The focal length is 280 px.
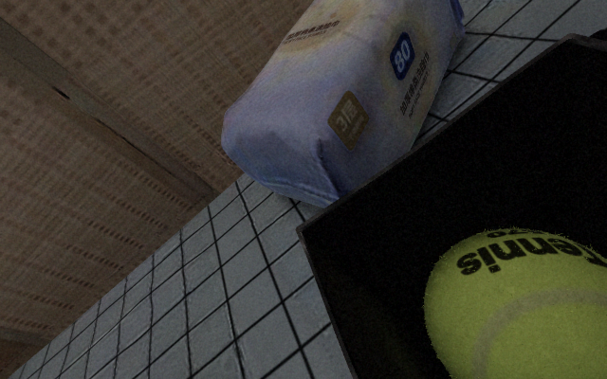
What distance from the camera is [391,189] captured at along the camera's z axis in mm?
94

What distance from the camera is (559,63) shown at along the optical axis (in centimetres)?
8.3

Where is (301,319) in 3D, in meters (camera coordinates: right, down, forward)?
(-0.002, 0.091, 0.196)

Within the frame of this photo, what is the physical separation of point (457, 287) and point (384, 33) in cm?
16.4

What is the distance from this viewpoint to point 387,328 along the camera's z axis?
0.115m

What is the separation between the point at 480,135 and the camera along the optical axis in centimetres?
9.1

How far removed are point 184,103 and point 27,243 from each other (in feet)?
1.390

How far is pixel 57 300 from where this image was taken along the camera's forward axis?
65.9cm

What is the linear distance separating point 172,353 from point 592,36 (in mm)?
316

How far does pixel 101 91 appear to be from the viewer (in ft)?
1.425

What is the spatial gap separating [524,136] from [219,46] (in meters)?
0.489

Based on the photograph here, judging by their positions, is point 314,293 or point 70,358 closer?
point 314,293

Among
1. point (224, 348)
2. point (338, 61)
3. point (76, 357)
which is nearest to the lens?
point (338, 61)

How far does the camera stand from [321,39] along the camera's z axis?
217mm

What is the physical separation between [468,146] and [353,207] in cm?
4.2

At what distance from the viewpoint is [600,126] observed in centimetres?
8.7

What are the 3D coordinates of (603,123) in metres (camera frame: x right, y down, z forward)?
(0.092, -0.020, 0.086)

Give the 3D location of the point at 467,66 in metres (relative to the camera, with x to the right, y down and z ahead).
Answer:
(0.145, -0.109, 0.249)

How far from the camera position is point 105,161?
0.494 metres

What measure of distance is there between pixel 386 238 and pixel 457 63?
227 mm

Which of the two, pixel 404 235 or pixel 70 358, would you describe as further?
pixel 70 358

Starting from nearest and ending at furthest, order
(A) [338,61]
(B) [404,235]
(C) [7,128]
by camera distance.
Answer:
(B) [404,235], (A) [338,61], (C) [7,128]

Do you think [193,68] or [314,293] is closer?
[314,293]
